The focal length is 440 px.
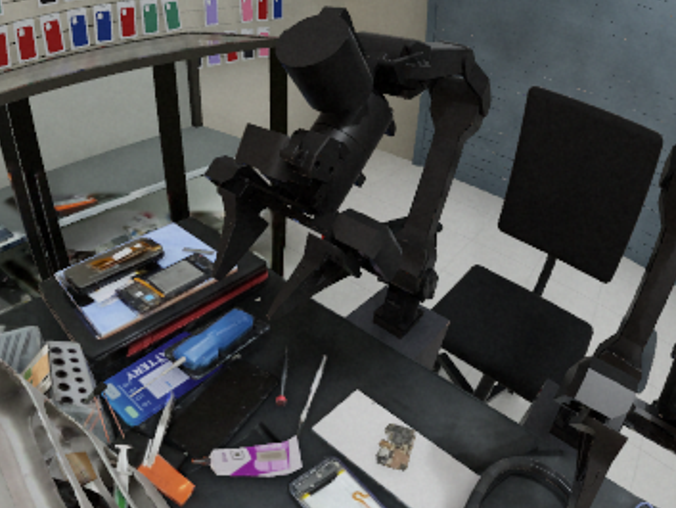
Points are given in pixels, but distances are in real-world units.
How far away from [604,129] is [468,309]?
0.657 meters

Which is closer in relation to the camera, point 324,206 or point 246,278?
point 324,206

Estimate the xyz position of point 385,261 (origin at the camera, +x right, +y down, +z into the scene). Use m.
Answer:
(0.035, 0.005, 0.317)

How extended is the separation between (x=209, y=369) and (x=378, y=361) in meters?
0.252

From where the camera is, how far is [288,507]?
446 mm

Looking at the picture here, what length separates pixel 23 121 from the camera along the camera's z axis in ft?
2.277

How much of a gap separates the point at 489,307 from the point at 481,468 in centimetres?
77.8

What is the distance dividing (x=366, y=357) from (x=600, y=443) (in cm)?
47.4

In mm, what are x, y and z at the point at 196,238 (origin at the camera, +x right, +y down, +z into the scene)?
(-261, -29, 781)

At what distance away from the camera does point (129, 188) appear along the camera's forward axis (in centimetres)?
108.1

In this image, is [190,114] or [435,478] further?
[190,114]

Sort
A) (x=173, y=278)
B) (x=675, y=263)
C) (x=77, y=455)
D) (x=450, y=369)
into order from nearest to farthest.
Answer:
(x=77, y=455) < (x=675, y=263) < (x=173, y=278) < (x=450, y=369)

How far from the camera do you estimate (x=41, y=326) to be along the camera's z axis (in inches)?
24.30

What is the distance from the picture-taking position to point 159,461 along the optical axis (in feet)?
1.505

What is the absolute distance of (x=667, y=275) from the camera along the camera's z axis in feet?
1.435

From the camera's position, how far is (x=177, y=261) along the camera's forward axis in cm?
70.5

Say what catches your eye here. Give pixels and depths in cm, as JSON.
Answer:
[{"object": "circuit board", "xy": [403, 447], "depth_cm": 52.4}, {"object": "office chair", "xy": [562, 206], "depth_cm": 125.8}]

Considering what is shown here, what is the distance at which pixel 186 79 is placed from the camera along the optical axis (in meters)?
1.436
